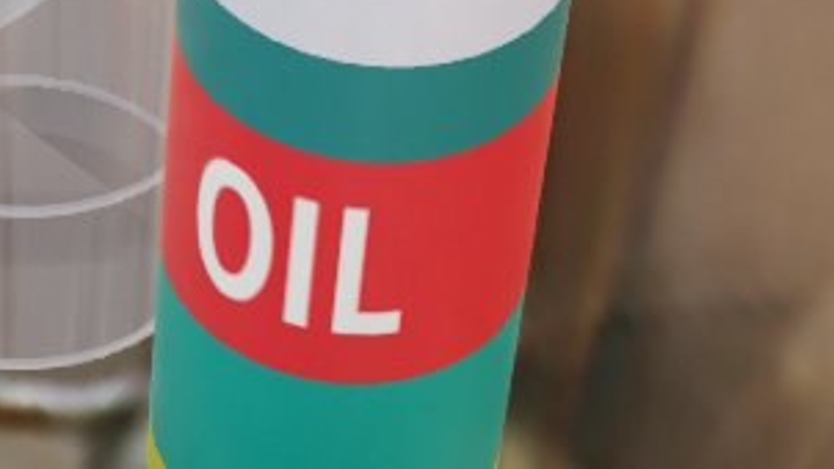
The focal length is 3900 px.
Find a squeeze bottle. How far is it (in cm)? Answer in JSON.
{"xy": [357, 169], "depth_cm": 37.2}
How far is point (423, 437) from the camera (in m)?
0.402
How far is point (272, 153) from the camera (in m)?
0.375
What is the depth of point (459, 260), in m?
0.385
